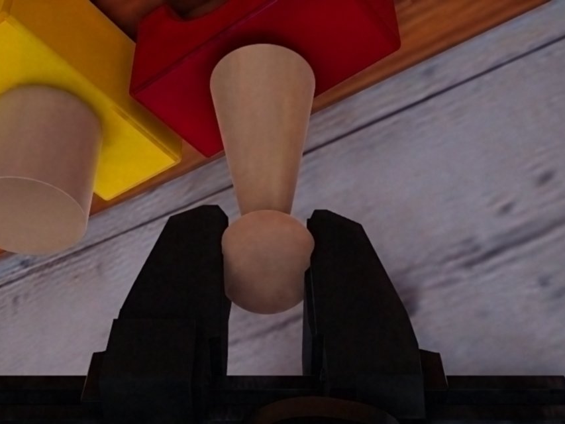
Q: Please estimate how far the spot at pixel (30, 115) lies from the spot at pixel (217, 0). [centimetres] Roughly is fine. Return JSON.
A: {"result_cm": 6}
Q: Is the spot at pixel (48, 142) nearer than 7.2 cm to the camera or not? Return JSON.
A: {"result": false}
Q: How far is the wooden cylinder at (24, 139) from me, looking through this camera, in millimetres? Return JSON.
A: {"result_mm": 178}
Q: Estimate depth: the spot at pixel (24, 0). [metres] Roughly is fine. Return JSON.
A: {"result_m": 0.18}
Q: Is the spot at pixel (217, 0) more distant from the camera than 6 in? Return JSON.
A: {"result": true}
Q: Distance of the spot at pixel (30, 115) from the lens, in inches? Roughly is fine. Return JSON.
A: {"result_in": 7}
